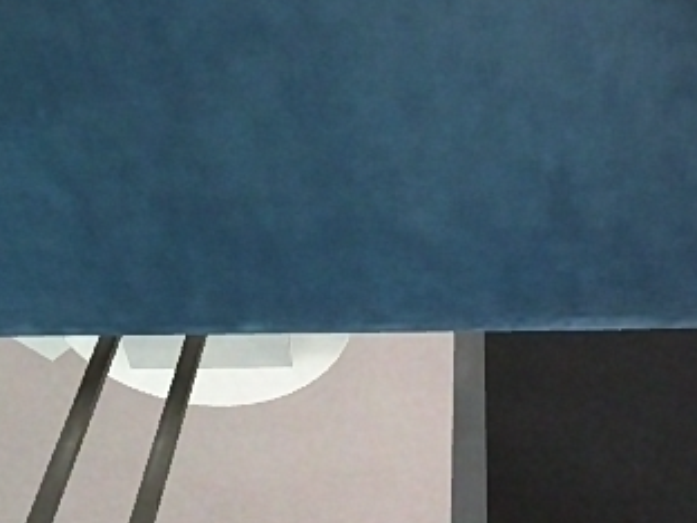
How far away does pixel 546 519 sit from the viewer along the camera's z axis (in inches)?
19.43

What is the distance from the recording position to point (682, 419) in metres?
0.547

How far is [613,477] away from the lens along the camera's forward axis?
515mm

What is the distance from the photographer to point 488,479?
510mm

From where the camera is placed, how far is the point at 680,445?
532 mm

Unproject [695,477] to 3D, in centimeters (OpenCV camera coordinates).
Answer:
(17.5, 10.9, 51.7)

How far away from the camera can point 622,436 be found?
1.755 ft

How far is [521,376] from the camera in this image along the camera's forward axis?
1.848 feet

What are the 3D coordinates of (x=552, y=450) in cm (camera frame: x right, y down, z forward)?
(10.3, 9.5, 52.6)

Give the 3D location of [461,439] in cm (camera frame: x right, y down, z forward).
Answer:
(7.0, 11.0, 65.0)

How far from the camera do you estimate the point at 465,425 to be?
63.2cm

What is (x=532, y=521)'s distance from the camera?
1.615 feet
